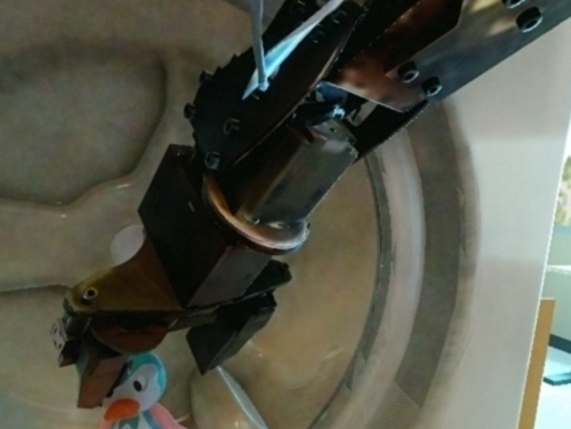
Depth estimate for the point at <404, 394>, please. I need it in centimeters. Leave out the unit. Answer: 20.1
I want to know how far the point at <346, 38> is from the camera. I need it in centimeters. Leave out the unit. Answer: 8.9
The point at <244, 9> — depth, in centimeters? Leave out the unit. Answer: 16.8
